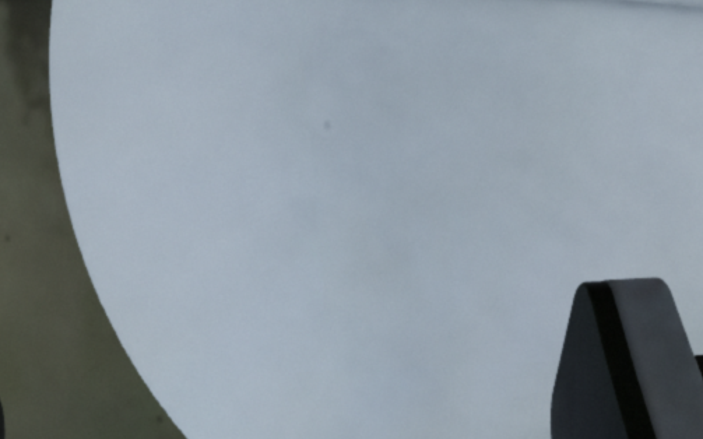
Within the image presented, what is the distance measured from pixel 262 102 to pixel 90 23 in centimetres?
16.5

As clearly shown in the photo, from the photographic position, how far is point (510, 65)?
744 millimetres

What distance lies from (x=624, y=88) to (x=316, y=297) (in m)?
0.291

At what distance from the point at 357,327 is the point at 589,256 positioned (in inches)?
7.60

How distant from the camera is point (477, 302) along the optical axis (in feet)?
2.481

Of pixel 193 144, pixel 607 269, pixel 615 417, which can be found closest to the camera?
pixel 615 417

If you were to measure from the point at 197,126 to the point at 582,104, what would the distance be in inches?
12.24

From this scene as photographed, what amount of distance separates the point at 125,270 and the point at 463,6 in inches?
14.02

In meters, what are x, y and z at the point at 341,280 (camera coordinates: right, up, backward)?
(-0.008, -0.050, -0.778)

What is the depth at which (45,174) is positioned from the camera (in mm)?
1615

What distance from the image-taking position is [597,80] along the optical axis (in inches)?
28.79

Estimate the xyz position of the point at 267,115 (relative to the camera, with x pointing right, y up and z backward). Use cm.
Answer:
(-6.8, 8.5, -78.6)

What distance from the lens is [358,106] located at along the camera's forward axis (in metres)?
0.770

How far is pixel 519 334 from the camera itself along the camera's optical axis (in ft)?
2.462

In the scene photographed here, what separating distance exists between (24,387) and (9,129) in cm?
44.2

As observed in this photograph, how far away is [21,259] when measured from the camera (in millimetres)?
1630

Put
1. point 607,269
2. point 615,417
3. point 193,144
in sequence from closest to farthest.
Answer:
point 615,417 → point 607,269 → point 193,144

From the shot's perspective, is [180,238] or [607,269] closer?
[607,269]

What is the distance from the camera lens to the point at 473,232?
2.477 feet

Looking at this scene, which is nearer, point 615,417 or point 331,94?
point 615,417

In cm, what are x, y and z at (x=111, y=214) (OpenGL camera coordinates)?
(-20.5, 0.4, -81.7)

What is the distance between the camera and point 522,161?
745 millimetres
